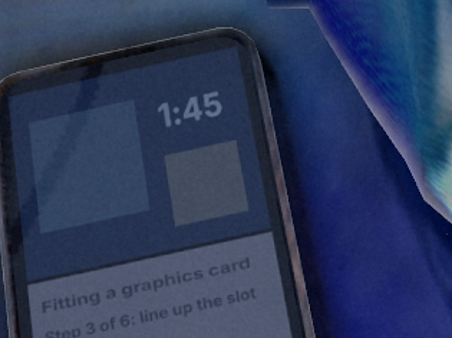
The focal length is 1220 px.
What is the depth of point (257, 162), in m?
0.31
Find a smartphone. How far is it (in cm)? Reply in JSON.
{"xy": [170, 315], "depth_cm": 30.1}
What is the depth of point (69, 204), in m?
0.32
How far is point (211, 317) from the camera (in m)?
0.30
